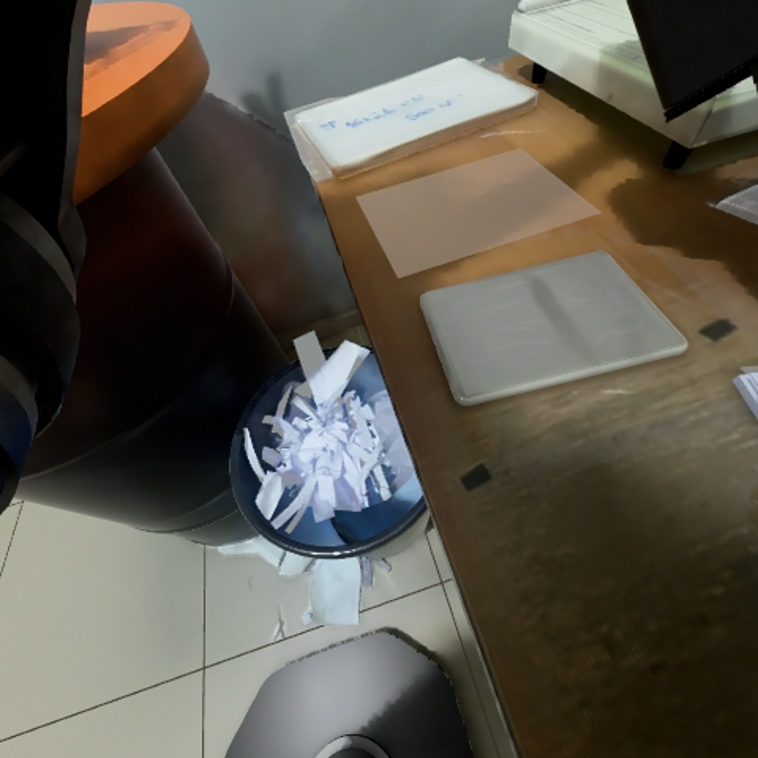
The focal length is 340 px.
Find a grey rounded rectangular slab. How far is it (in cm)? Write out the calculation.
Location: (581, 321)
Edge pixels: (445, 343), (643, 295)
Apparent size = sqrt((643 - 445)^2 + (343 - 295)^2) = 204 px
Real size ≈ 14.7 cm
Distance = focal length * real size / apparent size = 340 * 14.7 / 204 = 24.5 cm
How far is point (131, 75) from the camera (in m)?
0.294
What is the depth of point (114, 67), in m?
0.315
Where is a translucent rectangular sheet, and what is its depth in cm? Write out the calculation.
Location: (463, 220)
Edge pixels: (377, 237), (558, 179)
Apparent size = sqrt((558 - 377)^2 + (237 - 179)^2) = 190 px
Real size ≈ 19.5 cm
Distance = focal length * real size / apparent size = 340 * 19.5 / 190 = 34.9 cm
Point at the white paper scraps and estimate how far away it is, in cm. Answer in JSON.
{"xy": [367, 444], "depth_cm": 62.7}
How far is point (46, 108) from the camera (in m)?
0.105
